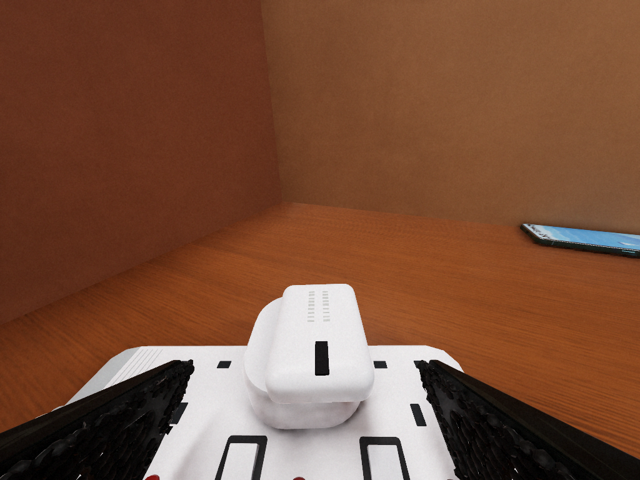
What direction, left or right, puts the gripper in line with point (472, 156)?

Right

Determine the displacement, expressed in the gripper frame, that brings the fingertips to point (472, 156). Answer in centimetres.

Right by 25.5 centimetres, up by 13.2 centimetres and forward by 28.4 centimetres

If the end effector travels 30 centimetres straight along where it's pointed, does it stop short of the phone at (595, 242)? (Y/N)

N

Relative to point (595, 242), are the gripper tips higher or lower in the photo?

Lower

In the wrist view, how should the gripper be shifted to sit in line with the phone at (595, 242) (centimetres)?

Right by 36.3 centimetres and up by 0.9 centimetres

